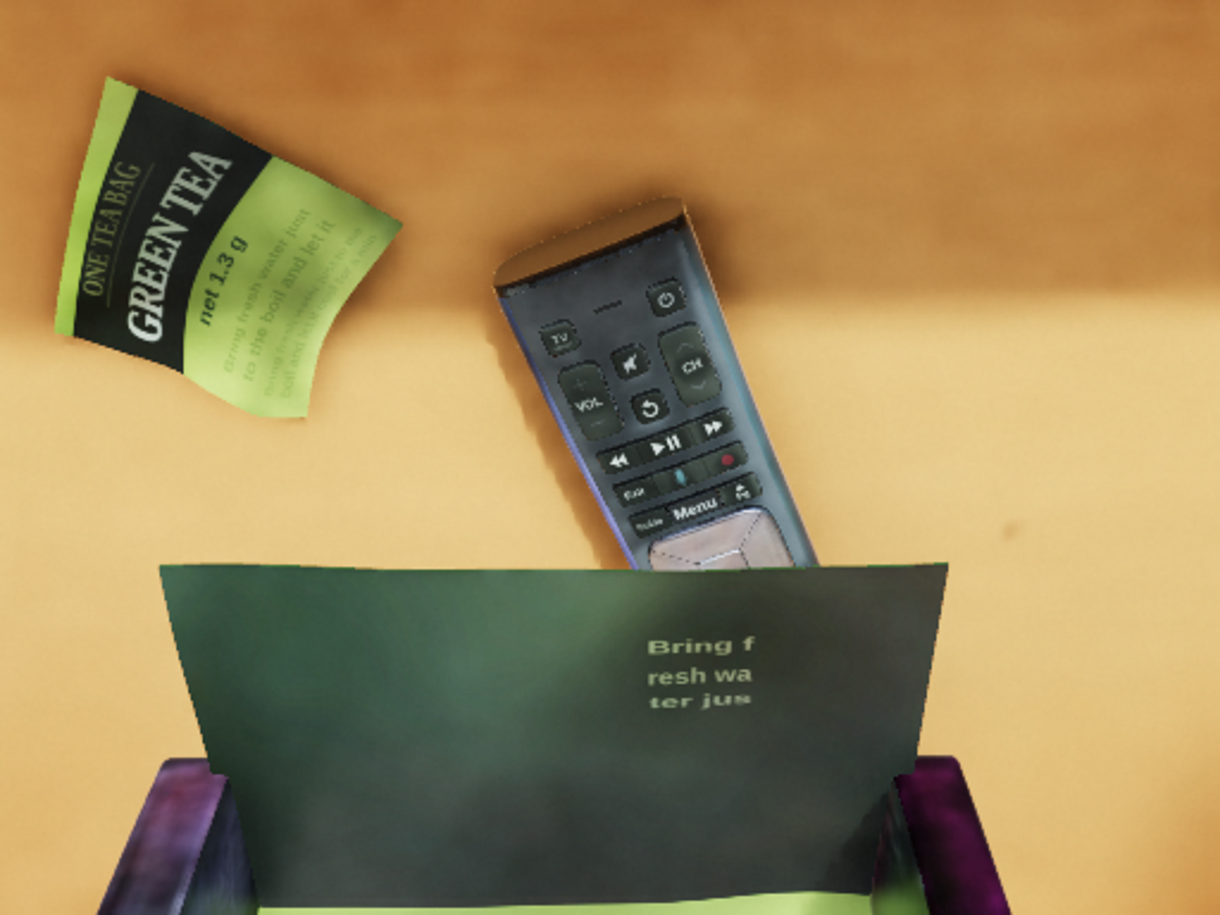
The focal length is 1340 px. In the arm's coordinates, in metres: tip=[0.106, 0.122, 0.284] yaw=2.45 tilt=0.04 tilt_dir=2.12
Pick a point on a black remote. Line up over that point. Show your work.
Black remote: at (687, 418)
Spot straight below the gripper: (554, 188)
Gap right in the picture: about 0.031 m
Gap up in the picture: about -0.051 m
Picture right, in the arm's axes = (cos(yaw), sin(yaw)) = (cos(2.45), sin(2.45)) = (-0.770, 0.638)
Picture up, in the arm's axes = (-sin(yaw), cos(yaw)) = (-0.638, -0.770)
Move = gap right * picture right + gap up * picture up = 0.031 * (-0.770, 0.638) + (-0.051) * (-0.638, -0.770) = (0.009, 0.059) m
Goal = tip + move = (0.106, 0.122) + (0.009, 0.059) = (0.115, 0.181) m
Distance to move = sqrt(0.009^2 + 0.059^2) = 0.060 m
Already lined up (within 0.02 m)? 0.060 >= 0.02, so no
